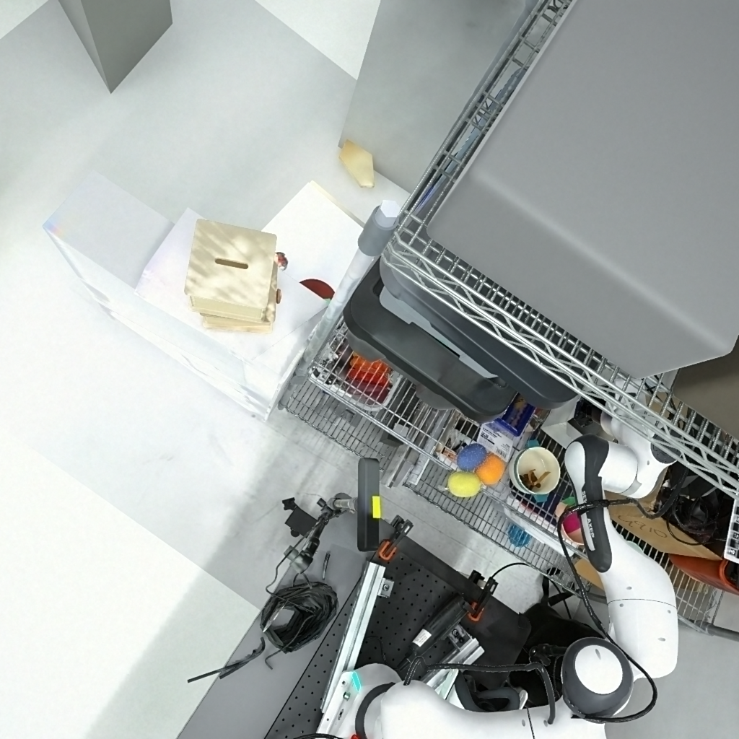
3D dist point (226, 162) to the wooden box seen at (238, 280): 1.39m
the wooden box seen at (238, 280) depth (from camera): 1.18m
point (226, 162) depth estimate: 2.36m
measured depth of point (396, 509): 2.23m
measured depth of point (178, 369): 2.15m
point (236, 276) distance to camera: 1.18m
